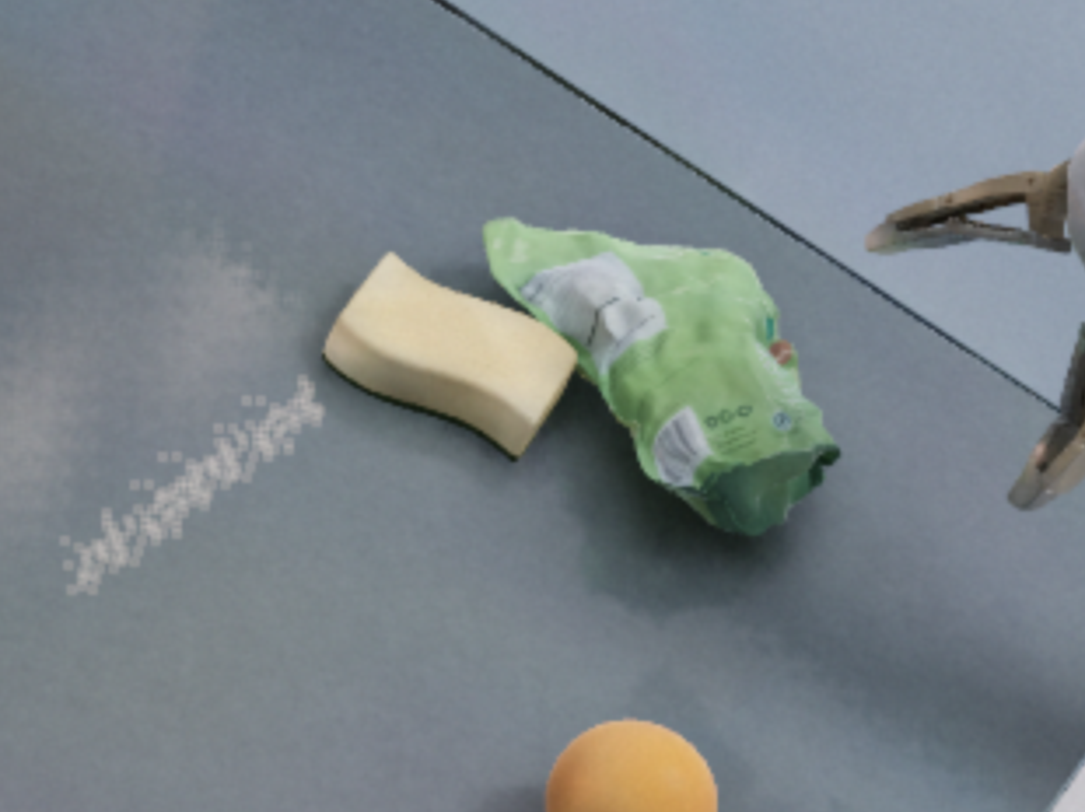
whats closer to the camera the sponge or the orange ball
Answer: orange ball
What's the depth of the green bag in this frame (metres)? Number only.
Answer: 1.26
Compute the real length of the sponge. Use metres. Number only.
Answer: 0.11
